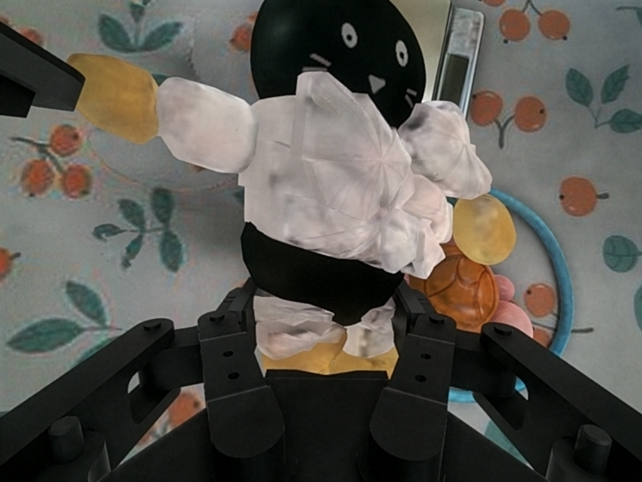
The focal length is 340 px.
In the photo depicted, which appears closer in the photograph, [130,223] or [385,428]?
[385,428]

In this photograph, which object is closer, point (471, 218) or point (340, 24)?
point (340, 24)

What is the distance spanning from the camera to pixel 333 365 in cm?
15.2

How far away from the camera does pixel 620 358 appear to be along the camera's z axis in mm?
204

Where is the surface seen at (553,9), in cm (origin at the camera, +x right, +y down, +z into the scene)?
(15.5, -15.5, 22.4)

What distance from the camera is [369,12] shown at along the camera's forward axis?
0.394 feet

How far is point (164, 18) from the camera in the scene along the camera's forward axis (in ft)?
0.749

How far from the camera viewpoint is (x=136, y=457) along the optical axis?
61 millimetres

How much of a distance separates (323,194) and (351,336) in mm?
65

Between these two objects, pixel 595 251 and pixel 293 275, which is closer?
pixel 293 275

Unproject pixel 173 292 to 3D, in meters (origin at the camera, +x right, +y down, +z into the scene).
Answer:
(-0.093, 0.033, 0.211)

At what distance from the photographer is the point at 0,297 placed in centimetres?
21.3

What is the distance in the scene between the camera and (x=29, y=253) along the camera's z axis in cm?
21.5

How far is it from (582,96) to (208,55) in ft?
0.812

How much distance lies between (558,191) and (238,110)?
20.4cm

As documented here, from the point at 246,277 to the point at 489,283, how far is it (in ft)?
0.465

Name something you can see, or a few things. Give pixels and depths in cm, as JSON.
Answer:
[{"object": "blue ring", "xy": [565, 327], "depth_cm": 20.1}, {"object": "black white plush toy", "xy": [326, 160], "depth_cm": 10.8}]

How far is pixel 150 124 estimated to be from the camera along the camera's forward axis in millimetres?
119
